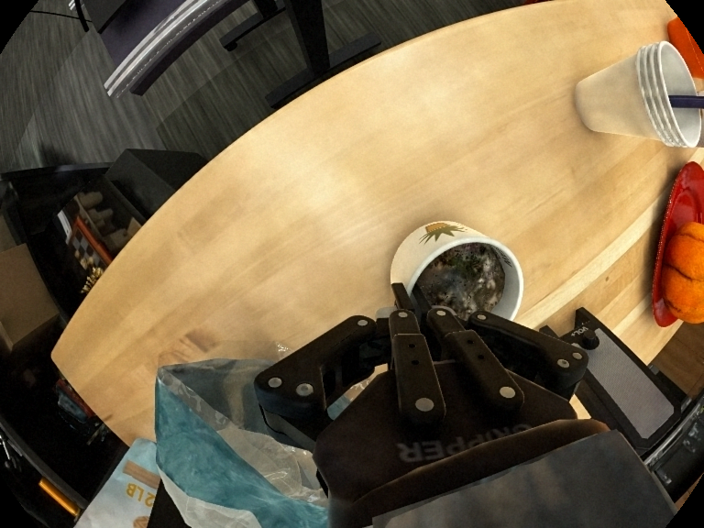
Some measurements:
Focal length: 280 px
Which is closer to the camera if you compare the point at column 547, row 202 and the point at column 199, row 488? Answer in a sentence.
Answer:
It looks like the point at column 199, row 488 is nearer.
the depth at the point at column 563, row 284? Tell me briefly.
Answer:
Close to 0.231 m.
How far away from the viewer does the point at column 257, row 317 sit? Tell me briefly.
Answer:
Roughly 0.232 m from the viewpoint.
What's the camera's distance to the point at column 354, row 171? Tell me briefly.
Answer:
Maybe 0.198 m.
